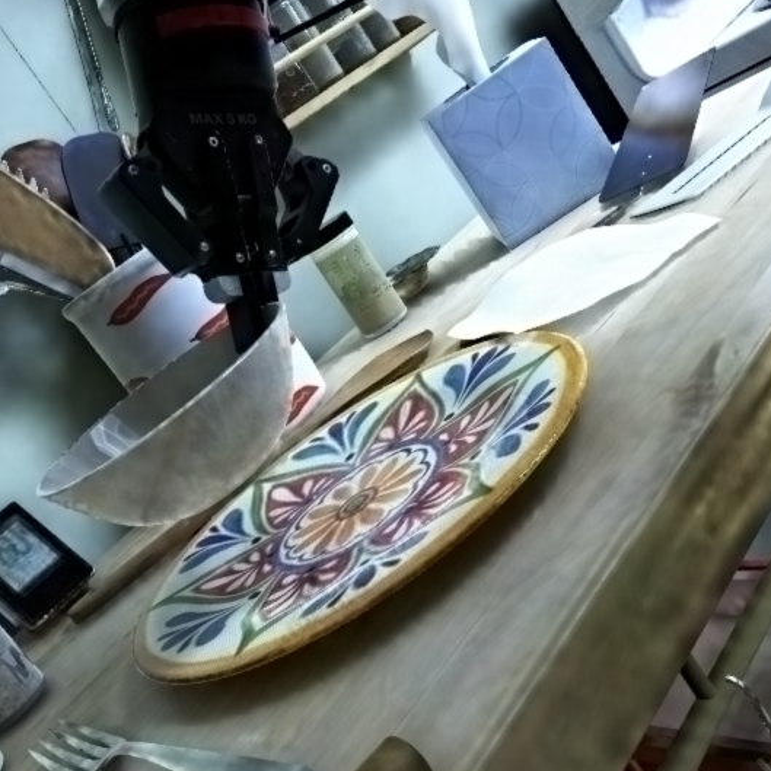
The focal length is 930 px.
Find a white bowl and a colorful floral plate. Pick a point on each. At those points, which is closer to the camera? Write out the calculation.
White bowl: pixel (198, 443), depth ≈ 37.9 cm
Colorful floral plate: pixel (439, 458), depth ≈ 45.9 cm
Depths: 37.9 < 45.9
Answer: white bowl
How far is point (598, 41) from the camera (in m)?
1.089
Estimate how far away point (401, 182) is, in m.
1.020
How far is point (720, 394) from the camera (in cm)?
35.6
